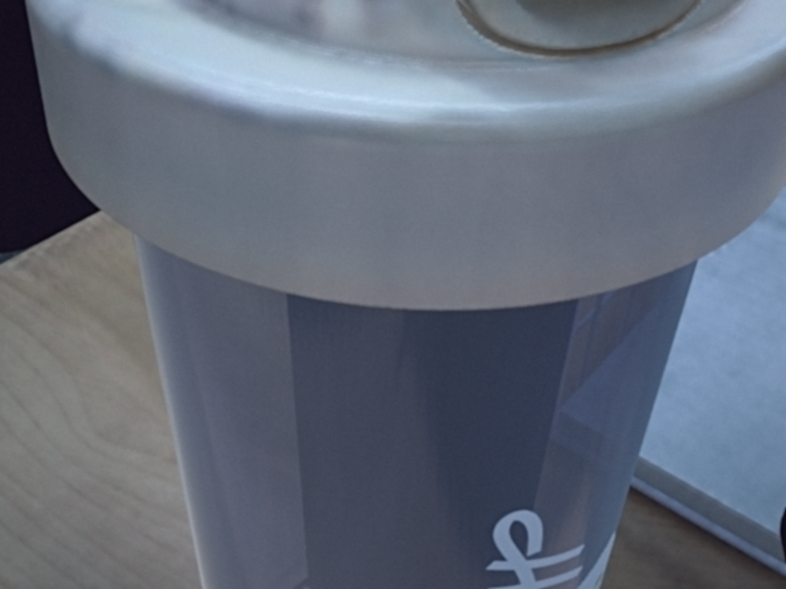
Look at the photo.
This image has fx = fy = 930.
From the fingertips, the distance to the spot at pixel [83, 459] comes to 167 mm.
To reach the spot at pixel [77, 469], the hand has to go left.
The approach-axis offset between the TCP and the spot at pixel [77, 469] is 98 mm.
